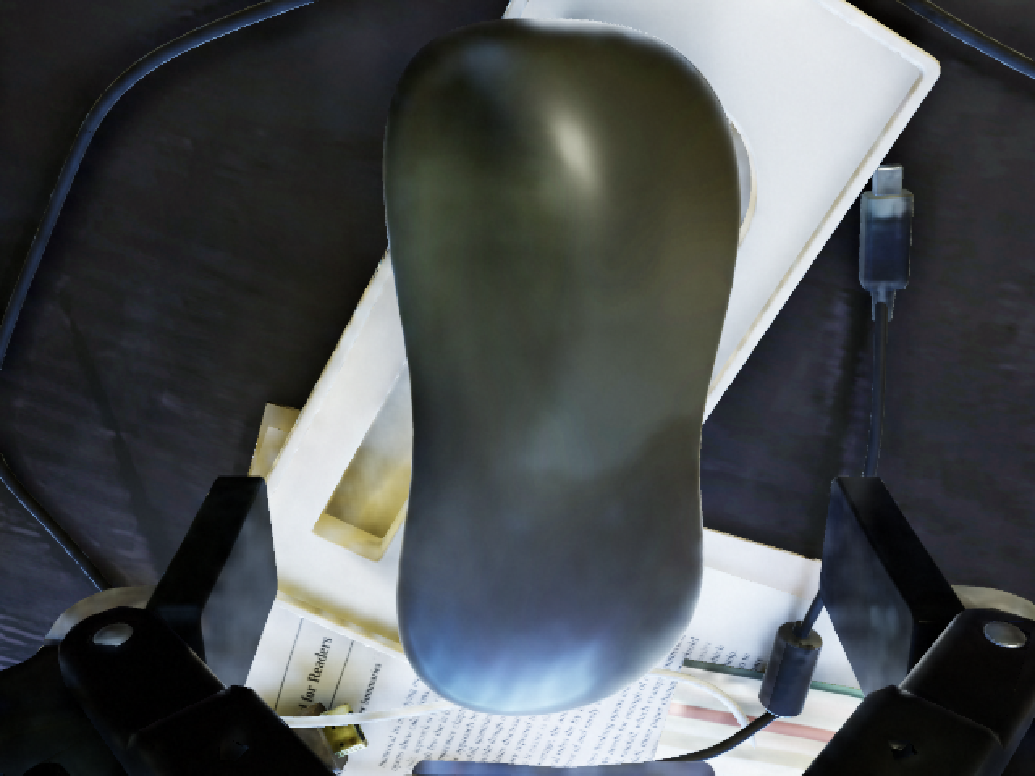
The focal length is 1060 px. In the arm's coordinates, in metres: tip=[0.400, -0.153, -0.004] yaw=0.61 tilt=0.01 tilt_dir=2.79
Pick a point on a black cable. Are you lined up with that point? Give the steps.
Black cable: at (235, 18)
Going straight down, the gripper lands at: (540, 380)
Error right in the image ≈ -0.069 m
Error up in the image ≈ 0.068 m
Image right, in the arm's axes = (cos(yaw), sin(yaw)) = (cos(0.61), sin(0.61)) = (0.820, 0.573)
Image up, in the arm's axes = (-sin(yaw), cos(yaw)) = (-0.573, 0.820)
Move = error right × image right + error up × image up = -0.069 × (0.820, 0.573) + 0.068 × (-0.573, 0.820) = (-0.096, 0.016) m
Goal = tip + move = (0.400, -0.153) + (-0.096, 0.016) = (0.304, -0.137) m
Distance to move = √((-0.096)² + 0.016²) = 0.097 m
Lined up (within 0.02 m)? 0.097 ≥ 0.02, so no
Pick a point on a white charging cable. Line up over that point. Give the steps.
White charging cable: at (363, 718)
Going straight down, the gripper lands at: (540, 380)
Error right in the image ≈ -0.050 m
Error up in the image ≈ -0.127 m
Image right, in the arm's axes = (cos(yaw), sin(yaw)) = (cos(0.61), sin(0.61)) = (0.820, 0.573)
Image up, in the arm's axes = (-sin(yaw), cos(yaw)) = (-0.573, 0.820)
Move = error right × image right + error up × image up = -0.050 × (0.820, 0.573) + (-0.127) × (-0.573, 0.820) = (0.032, -0.133) m
Goal = tip + move = (0.400, -0.153) + (0.032, -0.133) = (0.432, -0.286) m
Distance to move = √(0.032² + (-0.133)²) = 0.137 m
Lined up to begin with (within 0.02 m)? 0.137 ≥ 0.02, so no
